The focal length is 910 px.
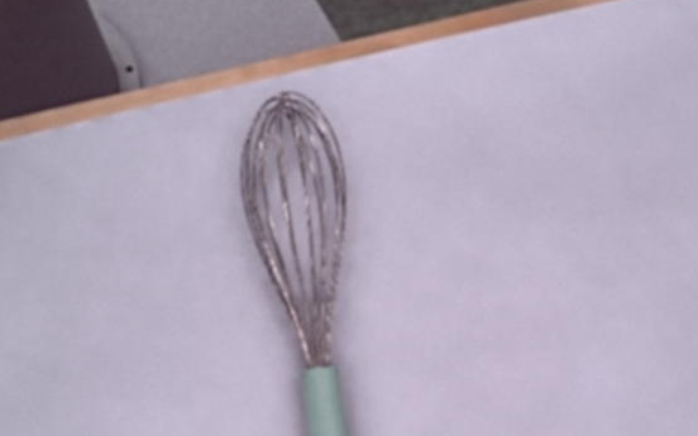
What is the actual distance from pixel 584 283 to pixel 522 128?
110mm

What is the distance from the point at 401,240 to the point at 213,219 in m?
0.12

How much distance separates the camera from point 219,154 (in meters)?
0.58

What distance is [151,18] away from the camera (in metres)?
0.86

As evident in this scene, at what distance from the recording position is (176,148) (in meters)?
0.58

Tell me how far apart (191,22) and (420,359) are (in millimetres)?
454

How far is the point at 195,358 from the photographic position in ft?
1.75

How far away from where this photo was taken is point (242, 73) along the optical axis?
0.62 meters

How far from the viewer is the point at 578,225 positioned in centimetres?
57.2

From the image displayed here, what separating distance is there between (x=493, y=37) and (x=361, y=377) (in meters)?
0.24

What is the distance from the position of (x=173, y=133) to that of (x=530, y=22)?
9.66 inches

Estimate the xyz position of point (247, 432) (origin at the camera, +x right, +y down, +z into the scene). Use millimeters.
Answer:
(-59, 125, 521)

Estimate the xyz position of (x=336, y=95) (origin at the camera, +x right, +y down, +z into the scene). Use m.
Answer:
(-0.007, -0.077, 0.595)

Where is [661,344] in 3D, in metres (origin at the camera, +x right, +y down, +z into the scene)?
(0.194, 0.078, 0.547)

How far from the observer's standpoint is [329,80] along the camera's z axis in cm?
59.9

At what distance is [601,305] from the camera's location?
21.83 inches

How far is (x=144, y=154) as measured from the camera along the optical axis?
57.7 centimetres
